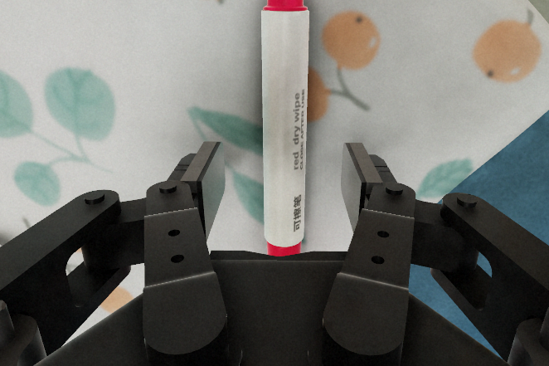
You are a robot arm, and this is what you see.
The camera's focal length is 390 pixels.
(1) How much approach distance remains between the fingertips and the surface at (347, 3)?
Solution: 1.8 cm
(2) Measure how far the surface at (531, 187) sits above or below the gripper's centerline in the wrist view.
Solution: Down: 1.8 cm
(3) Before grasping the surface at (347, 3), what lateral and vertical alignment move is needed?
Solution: Right: 2.4 cm, up: 6.0 cm
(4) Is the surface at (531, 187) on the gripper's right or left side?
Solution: Right
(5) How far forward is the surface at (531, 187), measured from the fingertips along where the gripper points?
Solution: 1.8 cm
